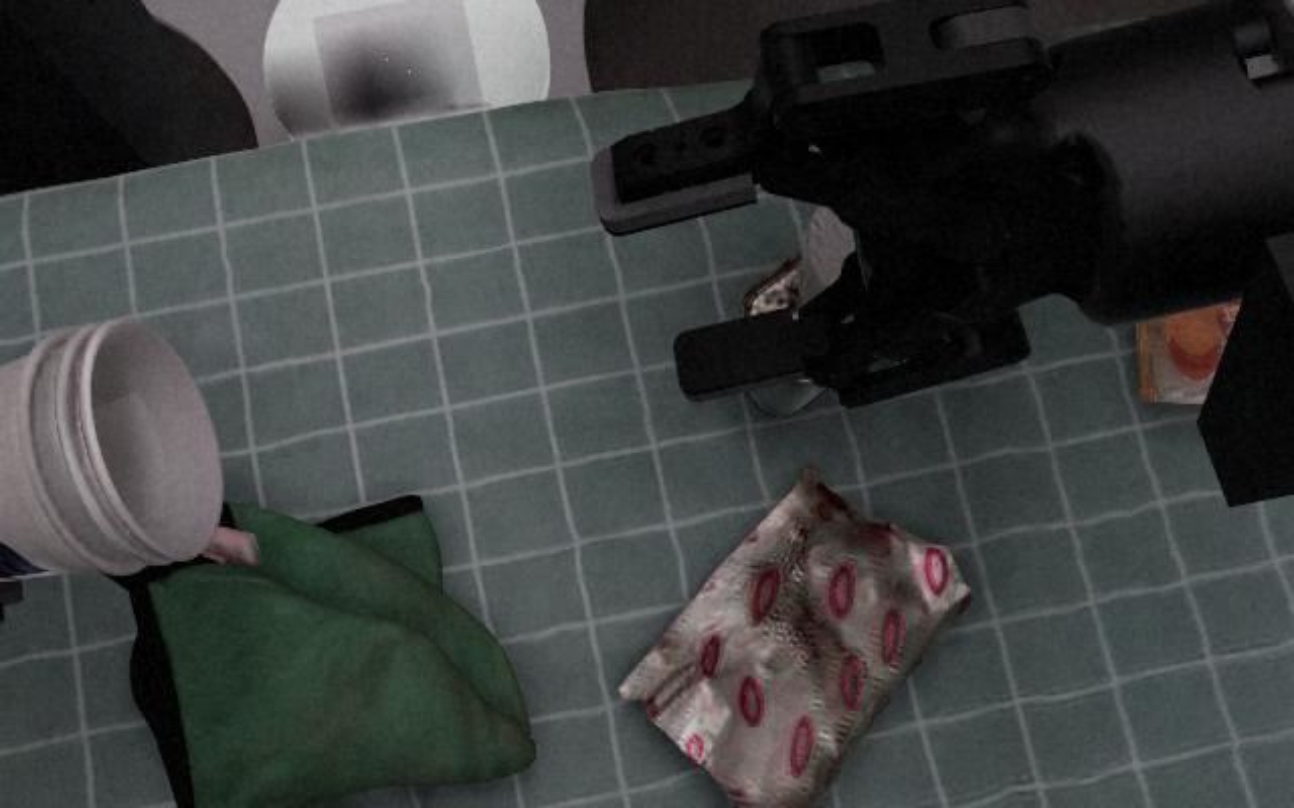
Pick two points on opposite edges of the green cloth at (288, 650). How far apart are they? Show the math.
Real size ≈ 16.4 cm
Edge pixels: (129, 673), (480, 623)
Size in the image = √((480 − 129)² + (673 − 623)²) = 355 px
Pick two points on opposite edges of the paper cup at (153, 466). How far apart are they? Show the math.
Real size ≈ 7.2 cm
Edge pixels: (105, 321), (185, 561)
Size in the image = √((185 − 105)² + (561 − 321)²) = 253 px
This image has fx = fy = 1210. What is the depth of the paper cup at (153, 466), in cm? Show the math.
Depth = focal length × real size ÷ size in the image = 1210 × 7.2 ÷ 253 = 34.4 cm
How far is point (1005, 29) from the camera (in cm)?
25.8
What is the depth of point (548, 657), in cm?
57.7
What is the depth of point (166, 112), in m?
0.905
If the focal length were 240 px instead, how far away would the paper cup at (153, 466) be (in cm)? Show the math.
Depth = focal length × real size ÷ size in the image = 240 × 7.2 ÷ 253 = 6.8 cm
